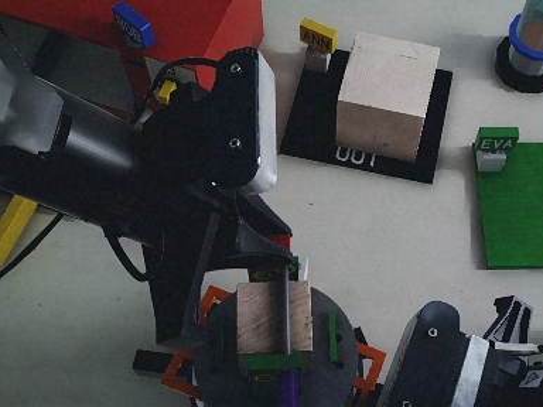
Prompt: So how far is the wooden cube located at 253,334 from the flask located at 522,50 (millimeters)? Just the number.
Response: 422

Prompt: Width of the large pale wooden cube located at 396,77 greater than 33 millimetres?
Response: Yes.

Prompt: What is the true 3D distance from the large pale wooden cube located at 396,77 to the rod located at 284,324 (millimeters)? Just the number.
Response: 293

Prompt: What is the maximum extent of the large pale wooden cube located at 396,77 (millimeters)? Just the number.
Response: 110

Prompt: Which is the closer of the two, the flask or the wooden cube located at 253,334?
Response: wooden cube

